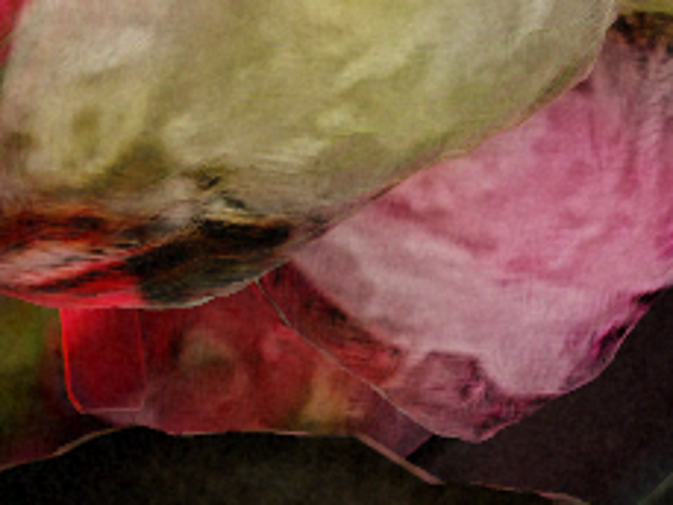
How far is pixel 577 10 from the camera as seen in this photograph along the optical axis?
17.8 cm

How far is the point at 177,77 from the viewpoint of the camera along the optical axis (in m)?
0.17

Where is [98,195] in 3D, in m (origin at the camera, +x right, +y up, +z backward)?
(-0.035, 0.009, -0.181)

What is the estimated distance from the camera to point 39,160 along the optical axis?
179 millimetres

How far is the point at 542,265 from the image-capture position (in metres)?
0.24

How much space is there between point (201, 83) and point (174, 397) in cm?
13.0

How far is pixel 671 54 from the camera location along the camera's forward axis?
228 millimetres

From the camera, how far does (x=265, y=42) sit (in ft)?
0.55

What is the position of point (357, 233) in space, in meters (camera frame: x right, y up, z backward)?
(0.003, 0.003, -0.228)

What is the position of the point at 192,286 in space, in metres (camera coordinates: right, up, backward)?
(-0.023, -0.005, -0.195)

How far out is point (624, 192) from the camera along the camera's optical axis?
232mm

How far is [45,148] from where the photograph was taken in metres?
0.18

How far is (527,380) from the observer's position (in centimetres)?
25.3

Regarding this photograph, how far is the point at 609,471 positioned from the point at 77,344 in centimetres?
11.2

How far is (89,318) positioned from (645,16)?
126mm
